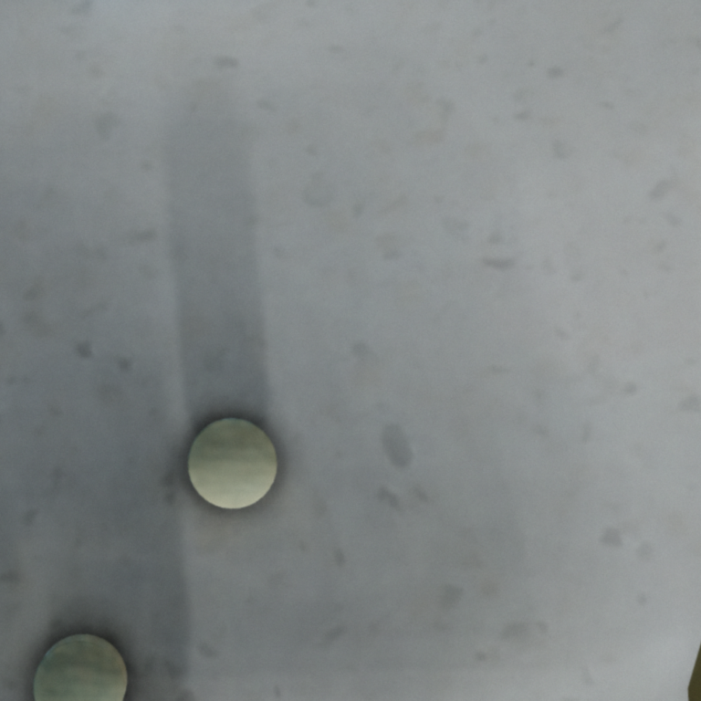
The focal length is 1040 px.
Distance, please: fingertips to the pale round pill at (240, 455). Use cm. Roughly is fine.

4 centimeters.

Which side of the fingers is the spot at (56, 698) on, and how far over (cm)? Roughly is fine.

3 centimeters left.

How far forward of the tool tip is the spot at (473, 500), along the tool axis (cm)? Roughly is fine.

4 centimeters.

